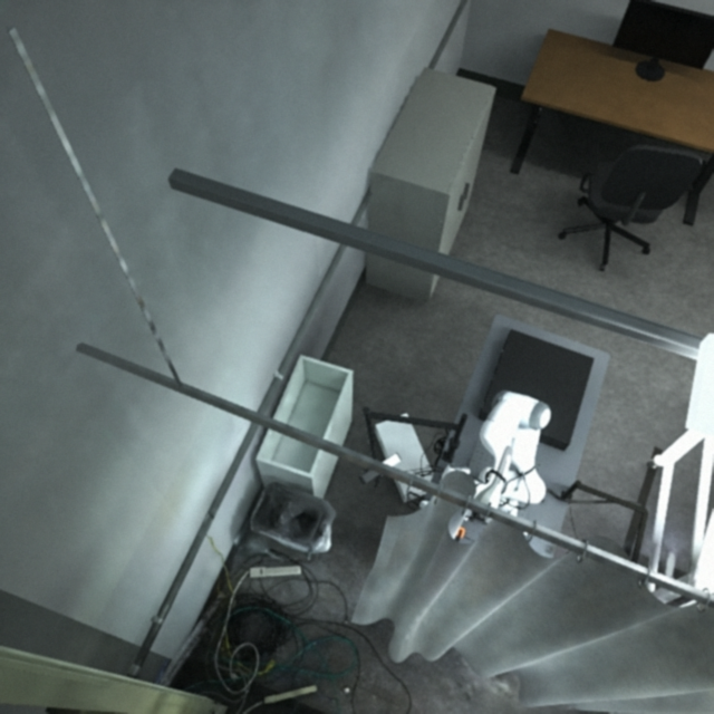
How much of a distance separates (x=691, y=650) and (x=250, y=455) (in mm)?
2199

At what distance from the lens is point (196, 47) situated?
168.4cm

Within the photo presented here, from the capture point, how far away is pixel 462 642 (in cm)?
330.0

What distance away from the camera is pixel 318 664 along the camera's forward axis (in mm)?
3567

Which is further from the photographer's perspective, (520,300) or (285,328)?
(285,328)

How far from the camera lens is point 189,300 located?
213.4 cm

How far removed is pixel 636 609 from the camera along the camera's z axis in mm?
1531

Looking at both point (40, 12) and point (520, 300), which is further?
point (520, 300)

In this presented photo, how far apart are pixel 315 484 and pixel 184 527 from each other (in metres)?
0.84

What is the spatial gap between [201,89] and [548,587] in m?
1.64

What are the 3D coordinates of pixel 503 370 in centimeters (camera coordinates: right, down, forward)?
(69.8, 6.6, 327.6)

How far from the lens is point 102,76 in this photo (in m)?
1.38

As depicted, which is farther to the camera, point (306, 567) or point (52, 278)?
point (306, 567)

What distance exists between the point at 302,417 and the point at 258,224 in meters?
1.53

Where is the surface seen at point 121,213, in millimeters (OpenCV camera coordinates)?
(-553, -336, 1613)

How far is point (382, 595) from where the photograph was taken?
8.958ft

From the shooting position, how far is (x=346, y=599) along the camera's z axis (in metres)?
3.72

